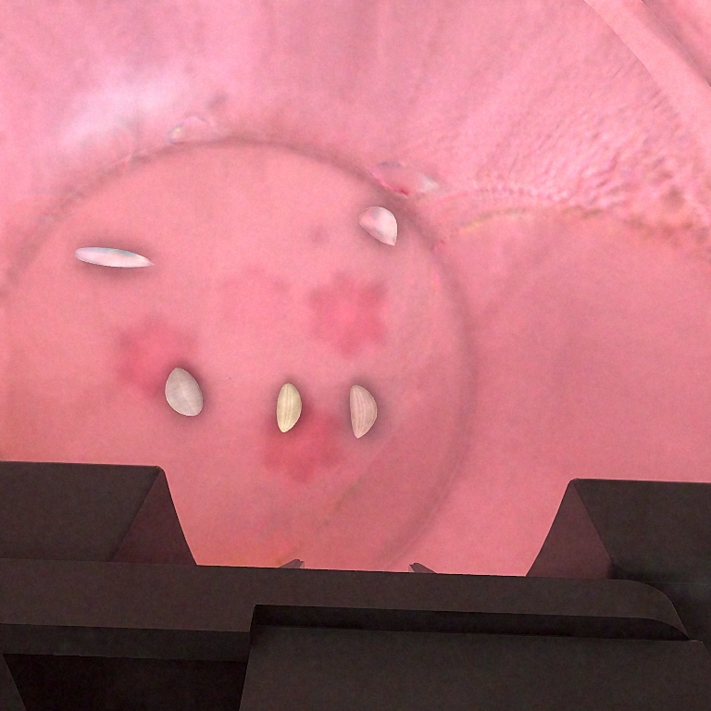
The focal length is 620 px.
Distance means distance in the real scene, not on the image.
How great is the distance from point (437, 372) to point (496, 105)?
4.80 inches

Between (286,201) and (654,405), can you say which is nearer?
(654,405)

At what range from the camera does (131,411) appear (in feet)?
0.958

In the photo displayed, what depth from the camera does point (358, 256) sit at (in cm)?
29.3

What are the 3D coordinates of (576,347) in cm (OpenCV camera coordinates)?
(8.5, -0.3, 23.7)

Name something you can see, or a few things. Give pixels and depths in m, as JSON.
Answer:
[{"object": "pale pink teardrop", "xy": [387, 228], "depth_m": 0.284}, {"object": "loose clove", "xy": [184, 402], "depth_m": 0.282}]

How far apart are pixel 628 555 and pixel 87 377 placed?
0.944 ft

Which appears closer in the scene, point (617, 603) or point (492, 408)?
point (617, 603)

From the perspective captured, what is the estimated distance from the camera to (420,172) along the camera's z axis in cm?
27.5

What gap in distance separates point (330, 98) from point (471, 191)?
74mm

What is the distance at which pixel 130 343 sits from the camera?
292mm

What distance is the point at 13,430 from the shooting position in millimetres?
294

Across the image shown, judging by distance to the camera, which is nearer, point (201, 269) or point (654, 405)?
point (654, 405)

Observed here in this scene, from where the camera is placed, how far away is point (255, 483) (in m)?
0.291

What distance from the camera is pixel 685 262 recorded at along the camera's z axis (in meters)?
0.183

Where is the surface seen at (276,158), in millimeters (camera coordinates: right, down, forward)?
(-38, -94, 294)

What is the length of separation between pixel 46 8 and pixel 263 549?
237mm

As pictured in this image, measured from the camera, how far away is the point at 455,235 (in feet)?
0.921
